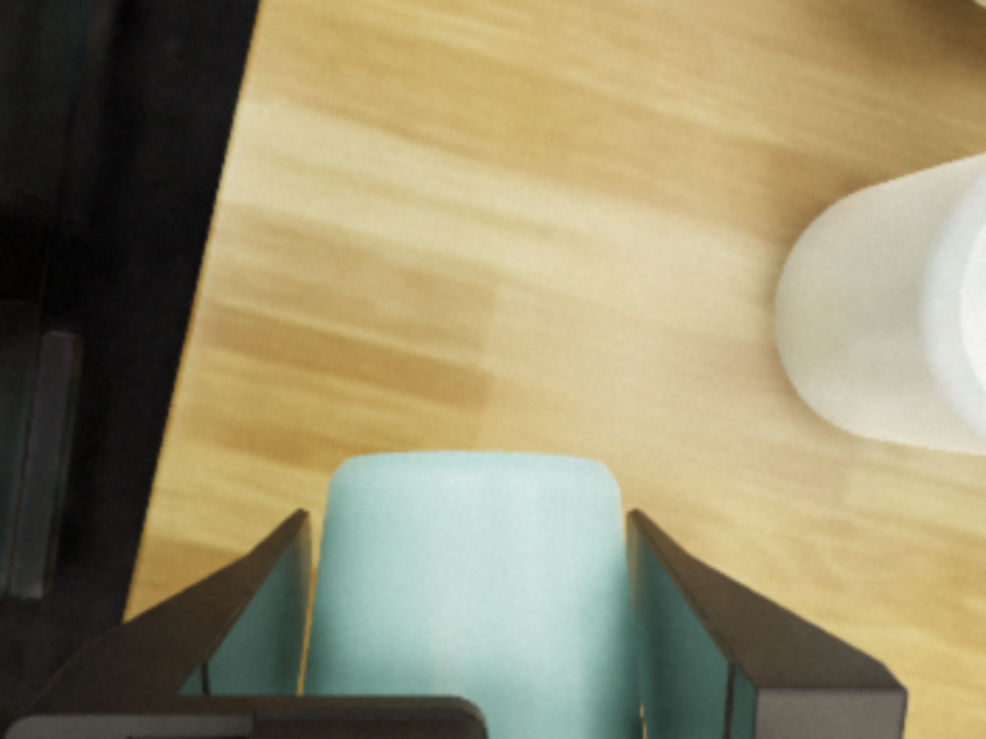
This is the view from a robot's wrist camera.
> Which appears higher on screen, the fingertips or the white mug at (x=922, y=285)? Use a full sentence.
In the 2D image, the white mug at (x=922, y=285) appears higher than the fingertips.
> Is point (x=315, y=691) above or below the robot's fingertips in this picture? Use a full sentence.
In the picture, point (x=315, y=691) is below the robot's fingertips.
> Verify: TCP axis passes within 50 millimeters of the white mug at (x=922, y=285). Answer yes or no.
no
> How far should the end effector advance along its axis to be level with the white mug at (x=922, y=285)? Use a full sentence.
Looking down the gripper's axis, the fingertips are behind the white mug at (x=922, y=285) by 1.3 centimeters.
